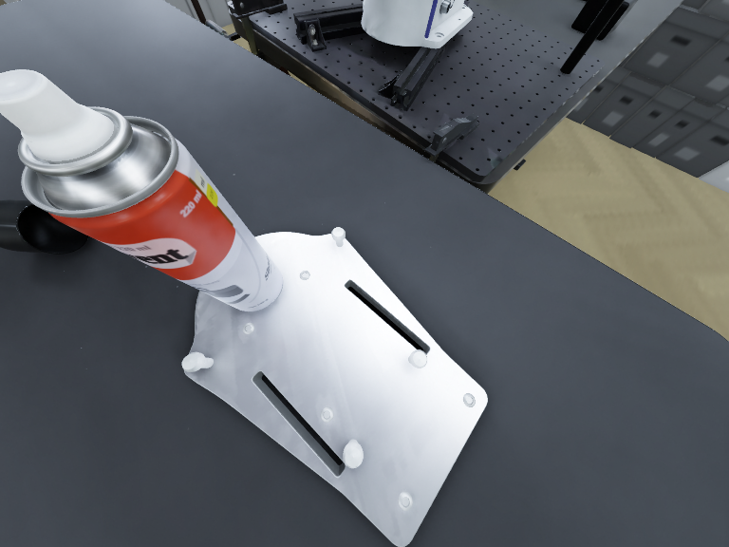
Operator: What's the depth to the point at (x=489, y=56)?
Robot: 43.8 cm
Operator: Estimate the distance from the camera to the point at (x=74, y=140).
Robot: 6.9 cm
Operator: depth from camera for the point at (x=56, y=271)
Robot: 23.4 cm
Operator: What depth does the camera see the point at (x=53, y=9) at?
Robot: 44.0 cm
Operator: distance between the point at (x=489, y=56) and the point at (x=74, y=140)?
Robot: 63.6 cm
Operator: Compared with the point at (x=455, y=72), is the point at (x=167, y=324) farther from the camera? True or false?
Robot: False
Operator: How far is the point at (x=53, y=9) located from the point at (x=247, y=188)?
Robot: 64.4 cm
